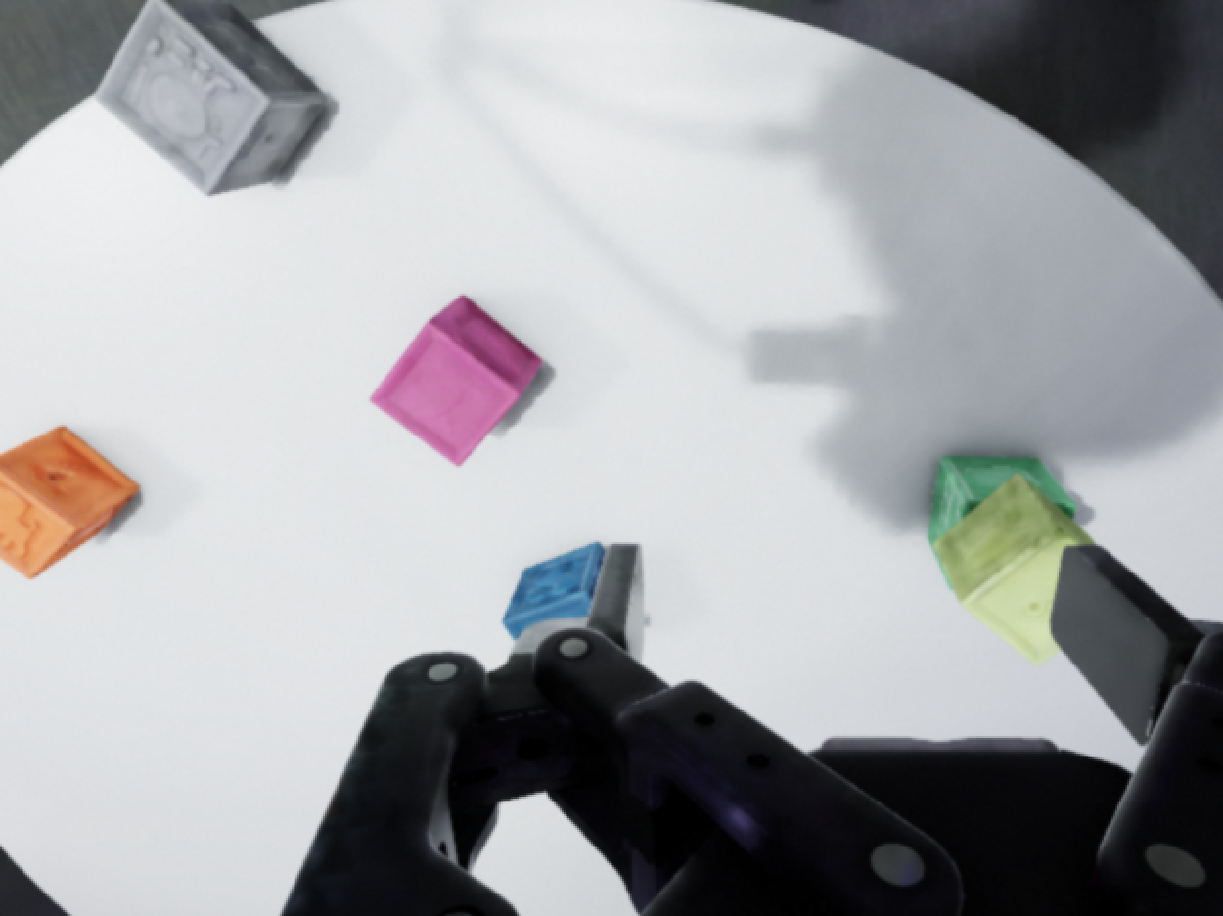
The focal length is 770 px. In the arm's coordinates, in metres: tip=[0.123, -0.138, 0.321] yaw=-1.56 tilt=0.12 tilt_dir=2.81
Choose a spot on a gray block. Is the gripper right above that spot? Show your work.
Gray block: pixel (208, 100)
Spot straight below the gripper: (775, 294)
Error right in the picture ≈ -0.241 m
Error up in the picture ≈ 0.090 m
Picture right, in the arm's axes = (cos(yaw), sin(yaw)) = (cos(-1.56), sin(-1.56)) = (0.011, -1.000)
Picture up, in the arm's axes = (-sin(yaw), cos(yaw)) = (1.000, 0.011)
Move = error right · picture right + error up · picture up = -0.241 · (0.011, -1.000) + 0.090 · (1.000, 0.011) = (0.087, 0.242) m
New position = tip + move = (0.123, -0.138) + (0.087, 0.242) = (0.210, 0.104) m
Length of the move = √(0.087² + 0.242²) = 0.257 m
Lined up (within 0.02 m)? 0.257 ≥ 0.02, so no
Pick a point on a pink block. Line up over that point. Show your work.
Pink block: pixel (490, 372)
Spot straight below the gripper: (775, 294)
Error right in the picture ≈ -0.135 m
Error up in the picture ≈ -0.026 m
Picture right, in the arm's axes = (cos(yaw), sin(yaw)) = (cos(-1.56), sin(-1.56)) = (0.011, -1.000)
Picture up, in the arm's axes = (-sin(yaw), cos(yaw)) = (1.000, 0.011)
Move = error right · picture right + error up · picture up = -0.135 · (0.011, -1.000) + (-0.026) · (1.000, 0.011) = (-0.027, 0.135) m
New position = tip + move = (0.123, -0.138) + (-0.027, 0.135) = (0.096, -0.003) m
Length of the move = √((-0.027)² + 0.135²) = 0.138 m
Lined up to begin with (within 0.02 m)? 0.138 ≥ 0.02, so no
